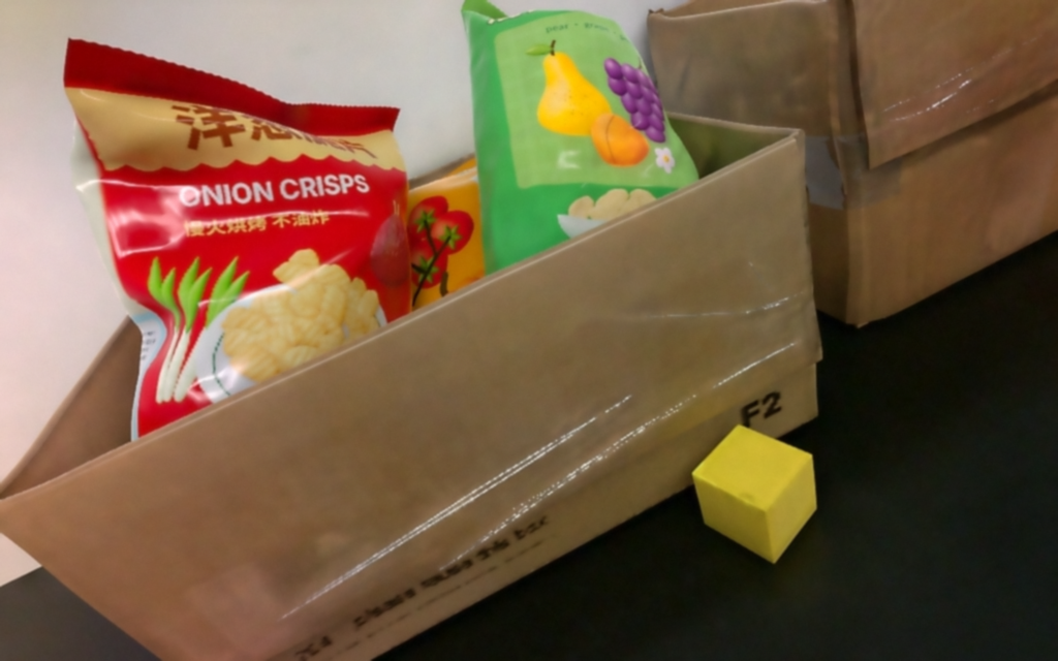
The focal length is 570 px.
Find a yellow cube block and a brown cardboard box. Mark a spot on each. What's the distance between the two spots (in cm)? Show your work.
Yellow cube block: pixel (736, 492), depth ~ 22.8 cm
Brown cardboard box: pixel (717, 285), depth ~ 22.2 cm
Difference in the image plane ~ 8.3 cm
Depth difference = 22.8 - 22.2 = 0.6 cm
Distance = sqrt(difference in the image plane**2 + depth difference**2) = sqrt(8.3**2 + 0.6**2) = 8.3 cm
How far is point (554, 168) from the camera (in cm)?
23.3
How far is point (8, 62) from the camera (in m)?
0.291
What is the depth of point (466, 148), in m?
0.385
